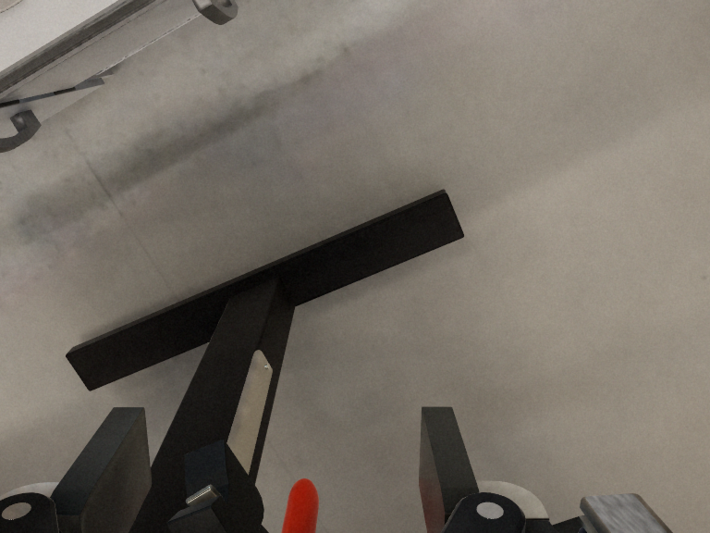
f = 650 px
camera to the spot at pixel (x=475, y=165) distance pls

0.885 m.

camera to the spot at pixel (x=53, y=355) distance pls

0.993 m.

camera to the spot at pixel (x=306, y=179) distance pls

0.894 m.

